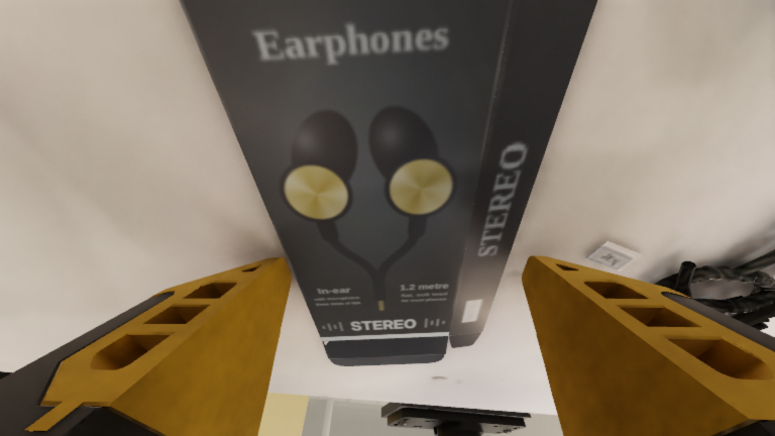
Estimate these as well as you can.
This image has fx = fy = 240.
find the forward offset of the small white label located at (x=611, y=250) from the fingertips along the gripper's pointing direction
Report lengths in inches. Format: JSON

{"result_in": 0.3}

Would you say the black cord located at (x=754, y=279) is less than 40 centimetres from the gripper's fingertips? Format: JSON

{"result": true}

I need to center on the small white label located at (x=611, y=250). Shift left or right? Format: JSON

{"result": "right"}

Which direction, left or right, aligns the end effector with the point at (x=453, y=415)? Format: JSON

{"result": "right"}

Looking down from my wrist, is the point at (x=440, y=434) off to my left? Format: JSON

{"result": false}

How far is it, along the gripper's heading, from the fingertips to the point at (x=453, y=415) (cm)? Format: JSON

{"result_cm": 4.3}

